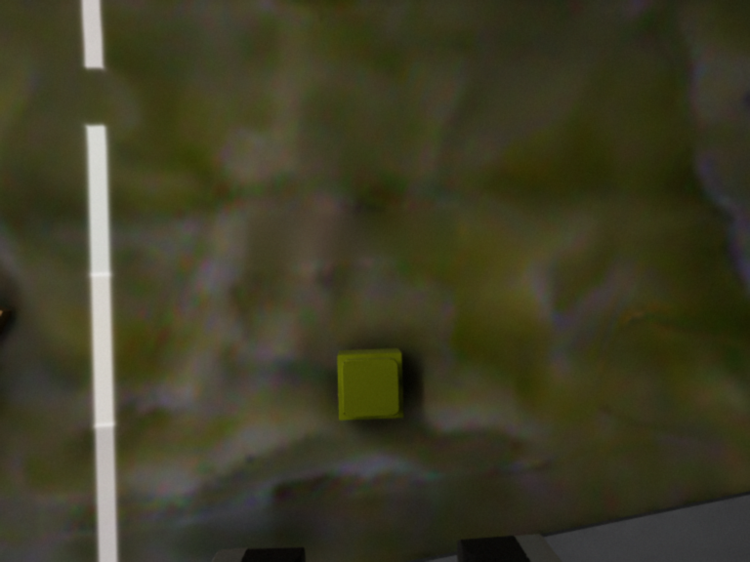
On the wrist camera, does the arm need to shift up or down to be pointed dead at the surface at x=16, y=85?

up

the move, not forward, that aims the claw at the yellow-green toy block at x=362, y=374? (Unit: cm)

left 0.4 cm, up 3.3 cm

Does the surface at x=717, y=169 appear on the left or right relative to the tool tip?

right

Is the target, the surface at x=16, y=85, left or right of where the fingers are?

left

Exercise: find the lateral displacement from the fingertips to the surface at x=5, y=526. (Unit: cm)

left 9.5 cm

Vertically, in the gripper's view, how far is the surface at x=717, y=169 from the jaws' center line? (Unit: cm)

up 8.7 cm

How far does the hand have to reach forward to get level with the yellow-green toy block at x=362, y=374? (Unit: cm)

approximately 2.3 cm

